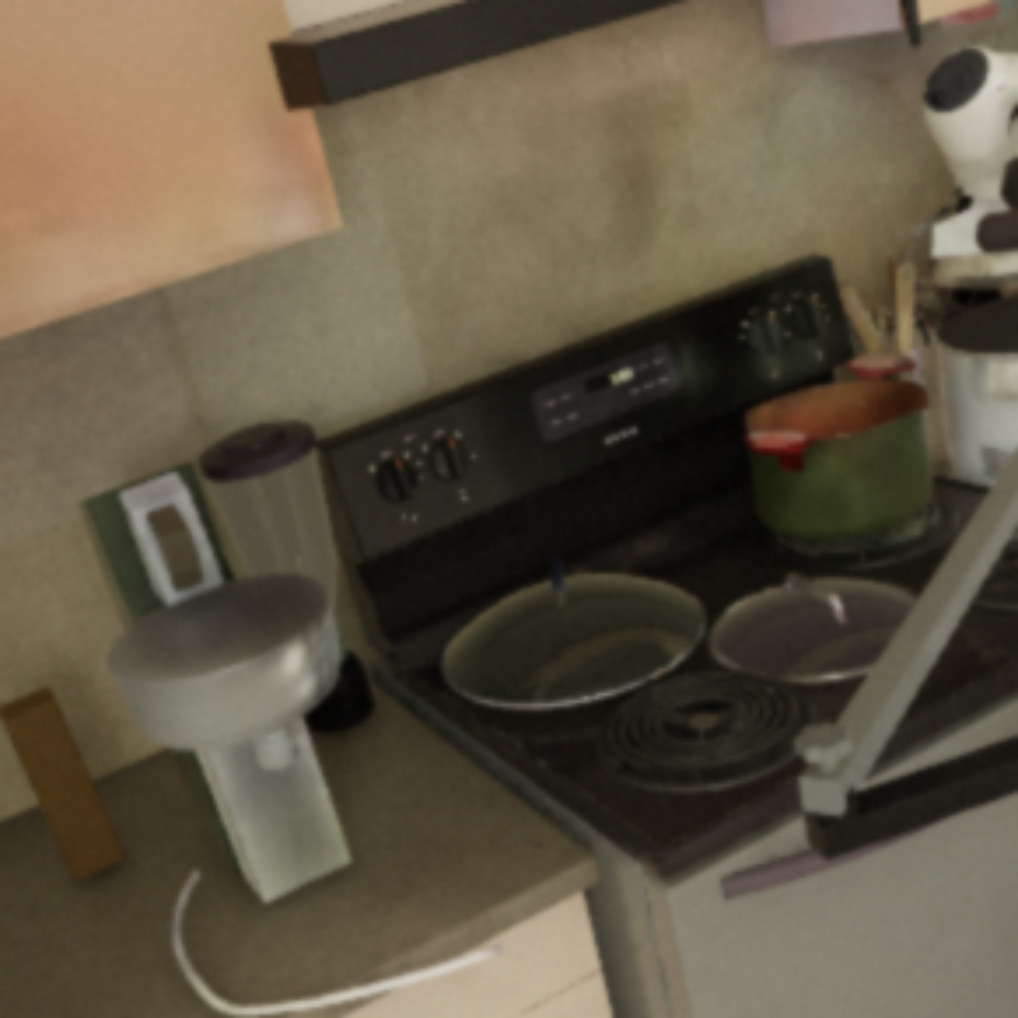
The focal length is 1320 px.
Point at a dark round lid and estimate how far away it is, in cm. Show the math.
Location: (246, 446)
Opposite edges: (199, 469), (314, 431)
Span in the image = √((314 − 199)² + (469 − 431)²) = 121 px
Physical span ≈ 13.4 cm
Depth = focal length × physical span / span in the image = 1320 × 13.4 / 121 = 146.2 cm
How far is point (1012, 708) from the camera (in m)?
1.323
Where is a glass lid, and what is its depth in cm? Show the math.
Location: (659, 620)
Opposite edges: (461, 631), (703, 631)
Span in the image = 703 − 461 = 242 px
Physical span ≈ 28.8 cm
Depth = focal length × physical span / span in the image = 1320 × 28.8 / 242 = 157.1 cm
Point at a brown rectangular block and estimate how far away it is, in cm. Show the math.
Location: (71, 806)
Opposite edges: (23, 696), (100, 870)
Span in the image = √((100 − 23)² + (870 − 696)²) = 190 px
Physical span ≈ 20.9 cm
Depth = focal length × physical span / span in the image = 1320 × 20.9 / 190 = 145.2 cm
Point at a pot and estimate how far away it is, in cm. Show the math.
Location: (830, 470)
Opposite edges: (752, 465), (926, 432)
Span in the image = √((926 − 752)² + (465 − 432)²) = 177 px
Physical span ≈ 20.7 cm
Depth = focal length × physical span / span in the image = 1320 × 20.7 / 177 = 154.4 cm
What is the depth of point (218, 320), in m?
1.553
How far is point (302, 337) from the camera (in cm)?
160.4
